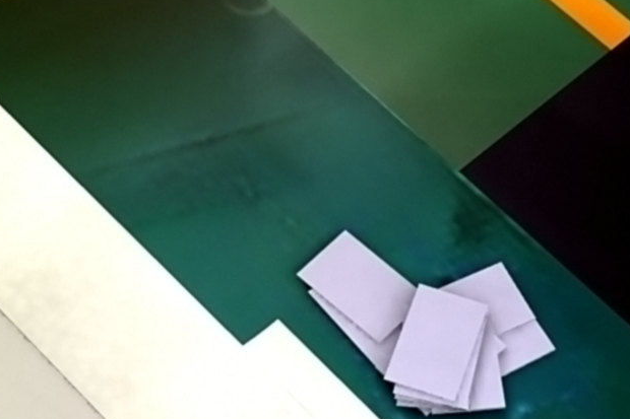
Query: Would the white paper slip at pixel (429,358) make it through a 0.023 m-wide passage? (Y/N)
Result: N
